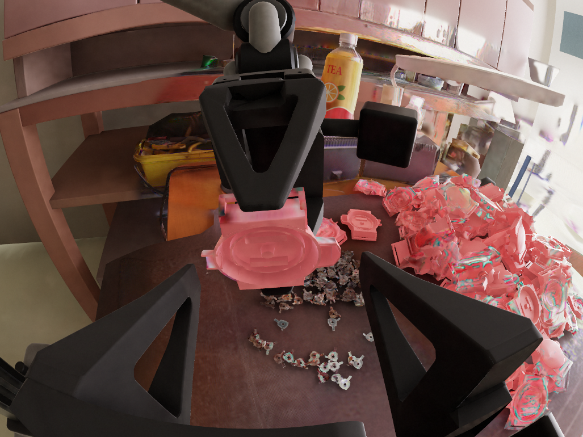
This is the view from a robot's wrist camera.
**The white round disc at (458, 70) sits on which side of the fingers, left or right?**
right

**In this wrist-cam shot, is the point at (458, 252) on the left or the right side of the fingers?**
right

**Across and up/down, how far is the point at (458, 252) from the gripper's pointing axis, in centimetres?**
right: 21.8 centimetres, then down: 10.4 centimetres

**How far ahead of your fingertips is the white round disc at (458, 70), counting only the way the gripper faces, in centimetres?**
around 3.9 centimetres

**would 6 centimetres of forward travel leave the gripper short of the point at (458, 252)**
yes

